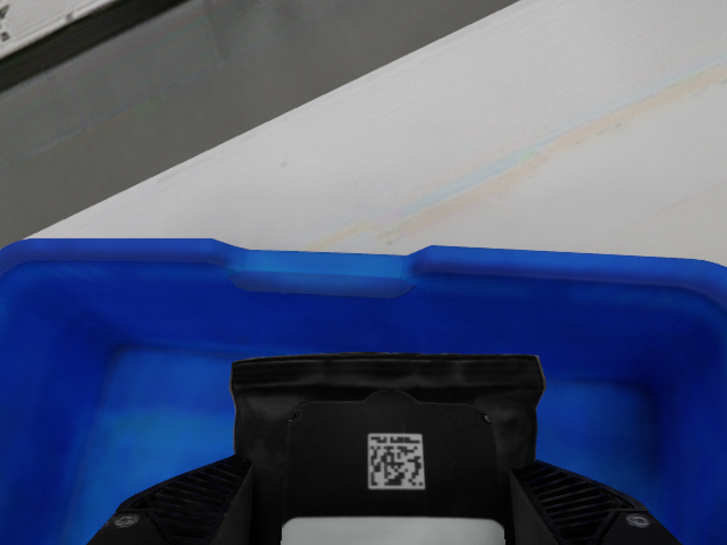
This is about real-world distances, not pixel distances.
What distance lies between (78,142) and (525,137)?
1.362 m

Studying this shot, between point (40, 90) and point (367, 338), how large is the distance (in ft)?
5.147

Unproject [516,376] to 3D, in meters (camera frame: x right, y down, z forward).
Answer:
(0.043, 0.029, 0.183)

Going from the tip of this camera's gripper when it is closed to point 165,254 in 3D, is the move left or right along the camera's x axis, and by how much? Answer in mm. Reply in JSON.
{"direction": "left", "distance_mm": 86}

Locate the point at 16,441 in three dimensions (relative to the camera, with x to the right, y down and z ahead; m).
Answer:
(-0.157, 0.076, 0.296)

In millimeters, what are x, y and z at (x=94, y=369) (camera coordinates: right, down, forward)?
(-138, 50, 337)

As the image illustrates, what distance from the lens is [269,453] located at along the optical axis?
170 mm

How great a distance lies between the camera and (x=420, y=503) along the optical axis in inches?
6.27

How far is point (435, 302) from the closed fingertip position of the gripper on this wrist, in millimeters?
87

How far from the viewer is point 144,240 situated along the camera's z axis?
276 mm

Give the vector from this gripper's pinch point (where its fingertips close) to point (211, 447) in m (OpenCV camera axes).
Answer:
(-0.077, 0.023, 0.126)

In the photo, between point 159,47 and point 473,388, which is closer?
point 473,388

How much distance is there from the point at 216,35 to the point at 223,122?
24.9cm

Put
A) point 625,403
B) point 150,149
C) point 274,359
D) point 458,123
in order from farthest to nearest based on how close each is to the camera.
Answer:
point 150,149 > point 458,123 > point 625,403 > point 274,359

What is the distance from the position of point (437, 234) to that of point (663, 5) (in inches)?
6.98

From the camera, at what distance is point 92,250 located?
28.0 centimetres

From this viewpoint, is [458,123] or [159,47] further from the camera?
[159,47]

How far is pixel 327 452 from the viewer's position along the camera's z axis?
16.7 centimetres

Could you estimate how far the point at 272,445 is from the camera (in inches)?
6.70

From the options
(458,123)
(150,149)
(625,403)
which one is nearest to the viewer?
(625,403)

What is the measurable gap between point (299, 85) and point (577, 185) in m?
1.142

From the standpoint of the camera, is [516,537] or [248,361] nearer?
[516,537]

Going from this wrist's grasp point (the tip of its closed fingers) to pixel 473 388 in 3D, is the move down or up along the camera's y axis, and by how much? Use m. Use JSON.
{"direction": "up", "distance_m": 0.029}

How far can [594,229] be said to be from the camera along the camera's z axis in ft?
1.030

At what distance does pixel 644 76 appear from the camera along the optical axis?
339mm

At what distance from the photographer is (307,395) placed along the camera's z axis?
0.178 meters

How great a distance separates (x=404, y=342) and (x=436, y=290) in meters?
0.047
